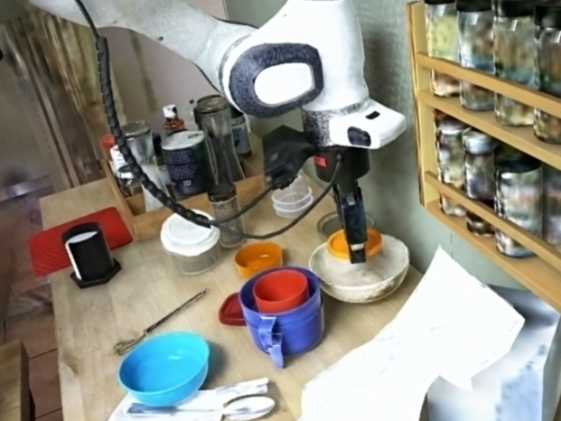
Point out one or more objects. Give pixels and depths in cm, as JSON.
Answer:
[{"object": "dark canister", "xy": [198, 178], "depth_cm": 119.5}, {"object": "blue bowl", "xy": [182, 360], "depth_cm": 85.6}, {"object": "white cloth", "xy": [397, 384], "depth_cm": 57.3}]

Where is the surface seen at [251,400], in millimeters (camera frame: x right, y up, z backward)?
(-35, -228, -769)

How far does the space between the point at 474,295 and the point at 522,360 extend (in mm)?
70

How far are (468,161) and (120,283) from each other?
2.216 ft

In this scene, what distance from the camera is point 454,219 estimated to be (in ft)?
2.146

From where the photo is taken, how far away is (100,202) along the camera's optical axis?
4.531 feet

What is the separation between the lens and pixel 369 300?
34.60 inches

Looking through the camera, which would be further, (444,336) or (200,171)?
(200,171)

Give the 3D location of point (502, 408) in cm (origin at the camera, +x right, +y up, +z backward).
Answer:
(21.4, -19.1, -61.8)

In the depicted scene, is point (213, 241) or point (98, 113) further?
point (98, 113)

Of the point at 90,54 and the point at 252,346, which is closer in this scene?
the point at 252,346

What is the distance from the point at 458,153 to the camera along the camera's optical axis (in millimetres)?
622

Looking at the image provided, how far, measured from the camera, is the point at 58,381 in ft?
7.550

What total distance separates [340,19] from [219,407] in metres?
0.479

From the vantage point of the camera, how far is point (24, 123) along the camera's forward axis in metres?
2.466

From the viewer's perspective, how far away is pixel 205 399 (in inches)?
31.09

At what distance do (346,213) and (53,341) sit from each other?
2047 millimetres

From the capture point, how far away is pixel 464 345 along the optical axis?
569mm
